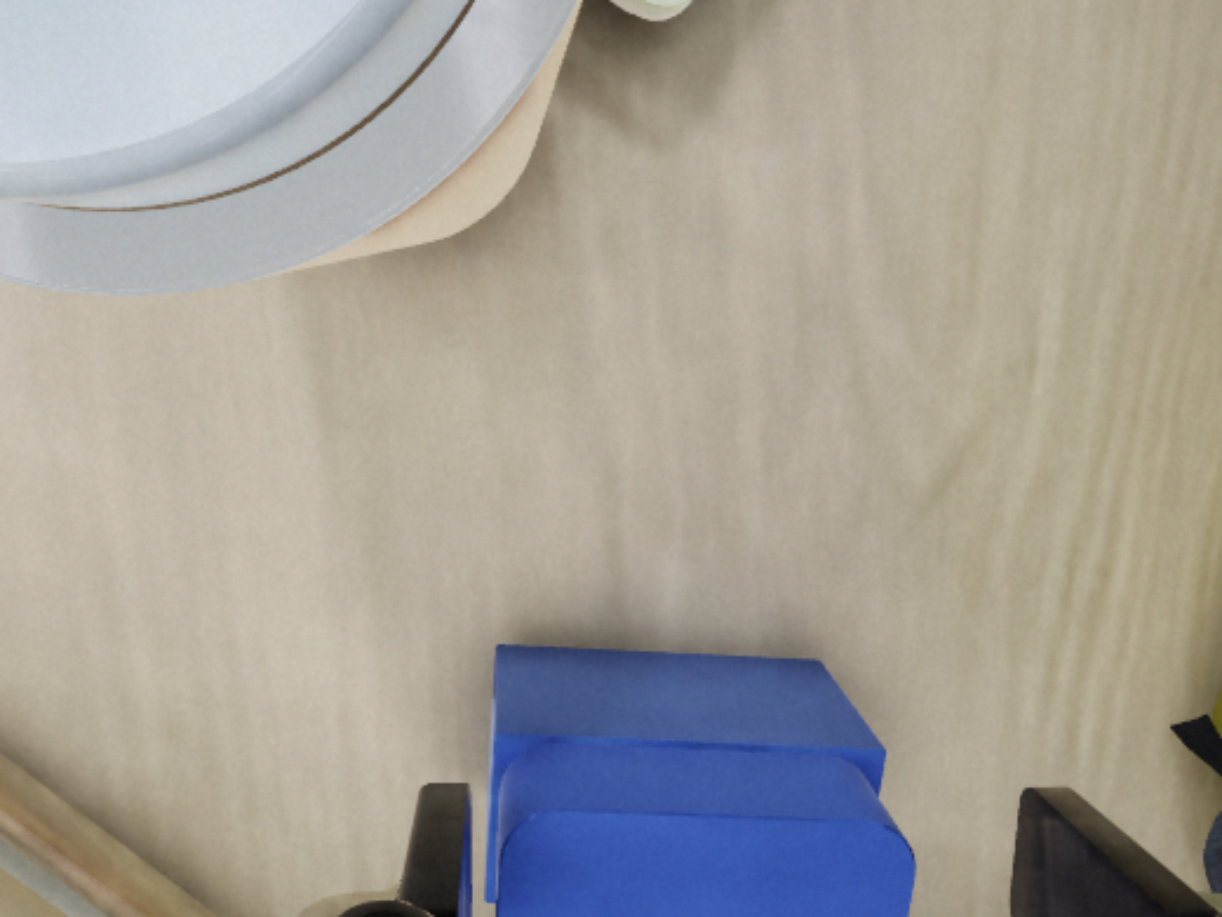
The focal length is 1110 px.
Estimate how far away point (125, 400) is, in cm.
19.4
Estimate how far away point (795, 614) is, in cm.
21.0
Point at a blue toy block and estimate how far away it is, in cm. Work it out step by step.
Pixel: (640, 842)
Endpoints: (486, 810), (899, 829)
Apparent size = √((899 − 486)² + (829 − 810)²) = 413 px
Actual size ≈ 6.1 cm
Depth = focal length × actual size ÷ apparent size = 1110 × 6.1 ÷ 413 = 16.4 cm
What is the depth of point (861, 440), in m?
0.20
